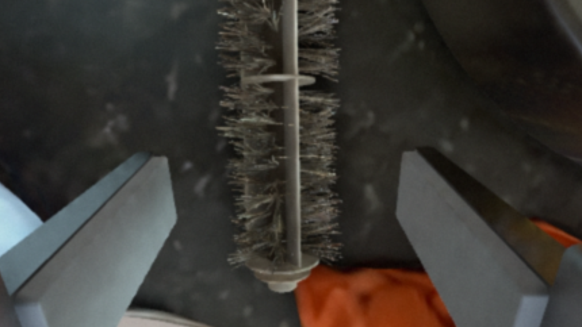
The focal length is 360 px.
### Which lies at a shorter distance from the camera: the spot at <133, 183> or the spot at <477, 45>?
The spot at <133, 183>

### how far apart the dark grey bristle brush seen at <280, 269> and the spot at <265, 111>
In cm, please.
6.2cm

### Can you estimate how far the spot at <470, 37> is from the spot at <477, 45>? In cm, please.
0.4cm

### For this image, determine the depth of the spot at <471, 50>. In cm, please.
13.9cm

### How far away from the viewer does the dark grey bristle brush seen at <280, 269> sit? In cm, please.
14.0cm

